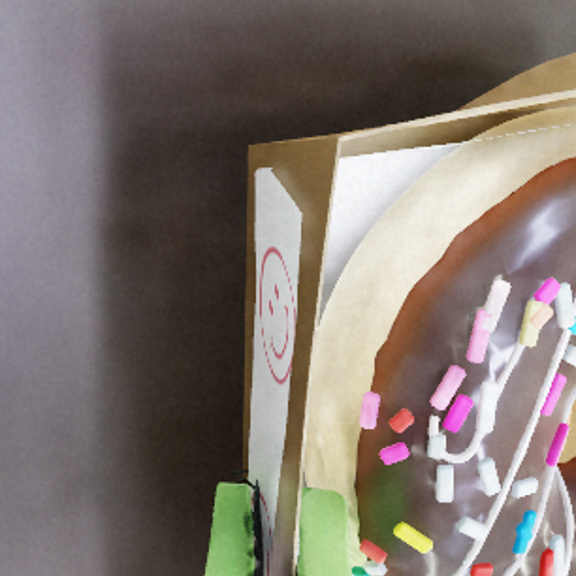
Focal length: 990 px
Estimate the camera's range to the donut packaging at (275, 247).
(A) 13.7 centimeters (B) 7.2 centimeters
(A)
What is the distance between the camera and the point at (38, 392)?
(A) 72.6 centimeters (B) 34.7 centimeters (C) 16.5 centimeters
(C)
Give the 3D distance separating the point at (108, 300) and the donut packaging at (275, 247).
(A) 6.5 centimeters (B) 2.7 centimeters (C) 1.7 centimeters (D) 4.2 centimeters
(D)
